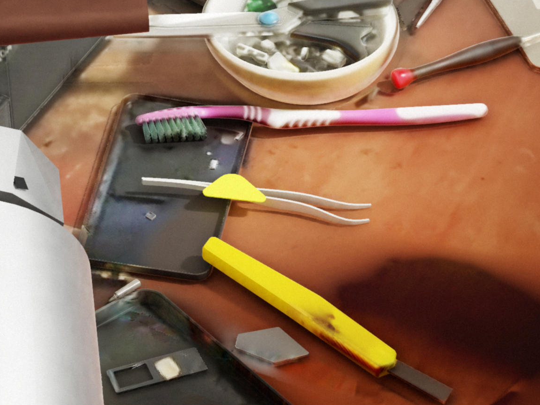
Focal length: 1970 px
Input: What distance separates the pink toothbrush at <453, 112> from the small black screwdriver at <464, 59>?
Options: 5.0 centimeters | 1.8 centimeters | 3.0 centimeters | 8.1 centimeters
Output: 5.0 centimeters
Input: Is distance camera to the curved tweezers at <285, 202> smaller than 40 centimeters?
Options: No | Yes
Output: No
Input: How much distance separates the camera from the thin metal opening plate at <278, 348>?
Options: 243.3 centimeters | 150.7 centimeters | 93.4 centimeters | 392.9 centimeters
Output: 93.4 centimeters
Input: distance camera the dark grey rectangular strip at <163, 373>
Options: 46.2 centimeters | 91.7 centimeters
Output: 91.7 centimeters
Input: what is distance of the small black screwdriver at <464, 59> to the camera
Options: 53.3 centimeters | 110.2 centimeters
Output: 110.2 centimeters
Input: Let me check the distance from the dark grey rectangular strip at <163, 373> to the scissors at <352, 2>.
Options: 14.2 centimeters | 7.4 centimeters | 3.8 centimeters | 27.2 centimeters
Output: 27.2 centimeters
Input: Could you check if the scissors at <352, 2> is closer to the camera than 53 centimeters?
Options: No | Yes
Output: No
